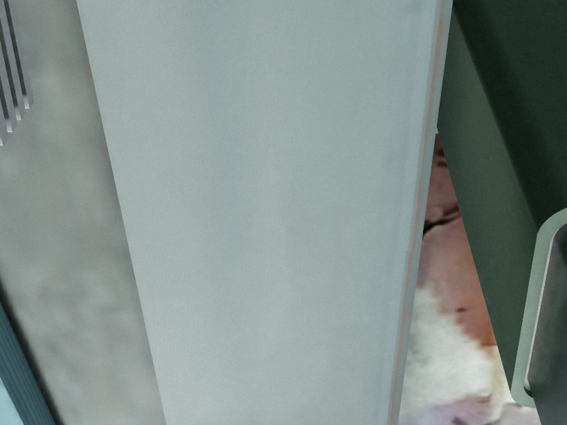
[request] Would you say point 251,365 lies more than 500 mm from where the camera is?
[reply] No
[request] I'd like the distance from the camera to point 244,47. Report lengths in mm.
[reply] About 138 mm.
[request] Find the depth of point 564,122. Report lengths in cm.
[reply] Its depth is about 37.7 cm.
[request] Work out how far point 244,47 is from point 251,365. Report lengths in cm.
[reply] Just about 9.1 cm.
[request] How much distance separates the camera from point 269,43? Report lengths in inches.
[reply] Around 5.4 in.
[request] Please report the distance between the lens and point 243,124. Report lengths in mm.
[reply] 149 mm from the camera.
